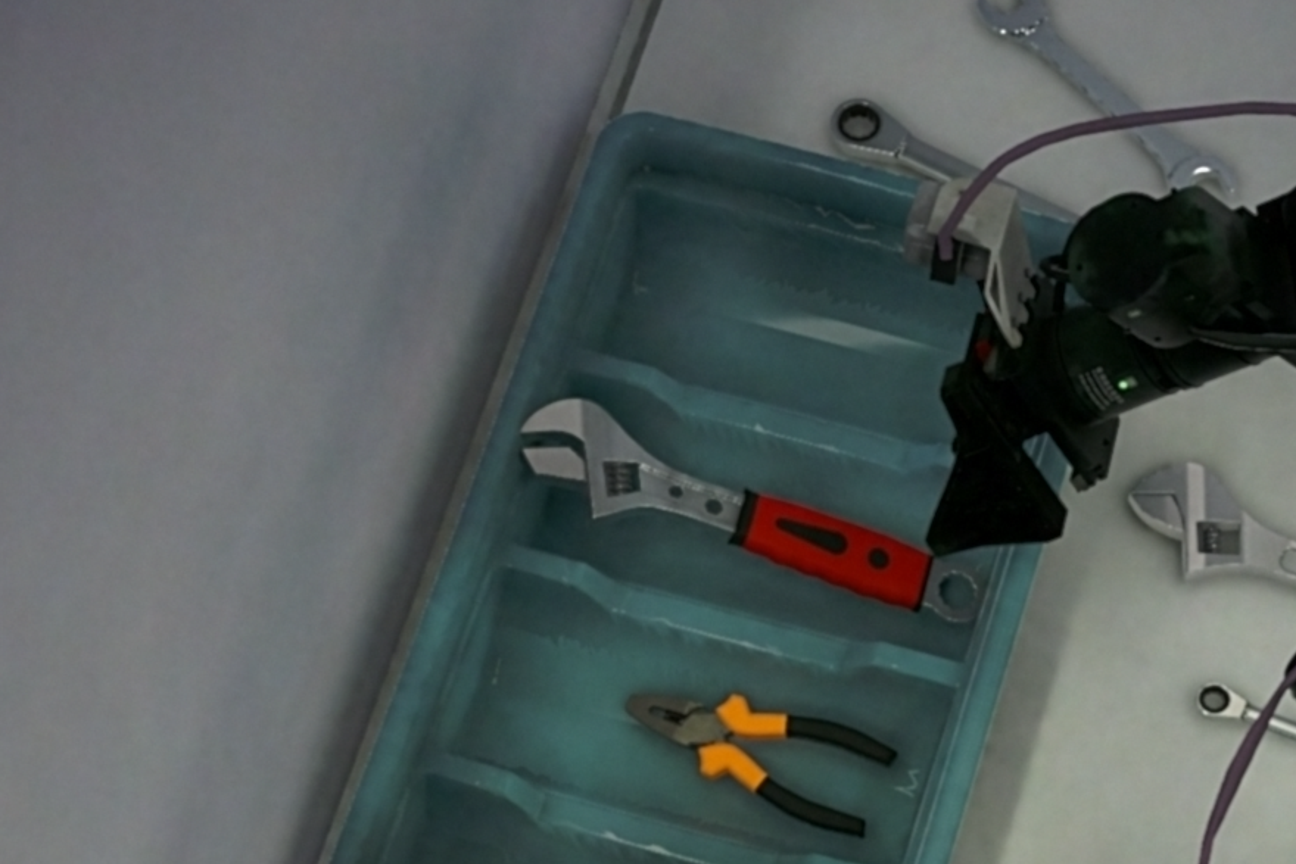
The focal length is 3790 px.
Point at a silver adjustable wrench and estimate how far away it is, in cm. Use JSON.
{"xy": [1177, 495], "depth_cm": 205.6}
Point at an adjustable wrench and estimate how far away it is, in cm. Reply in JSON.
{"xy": [759, 518], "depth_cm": 200.4}
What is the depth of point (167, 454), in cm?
155.2
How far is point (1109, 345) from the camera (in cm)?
179.4
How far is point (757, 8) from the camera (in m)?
2.183
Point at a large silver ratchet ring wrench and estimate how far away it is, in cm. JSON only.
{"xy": [875, 146], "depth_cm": 213.8}
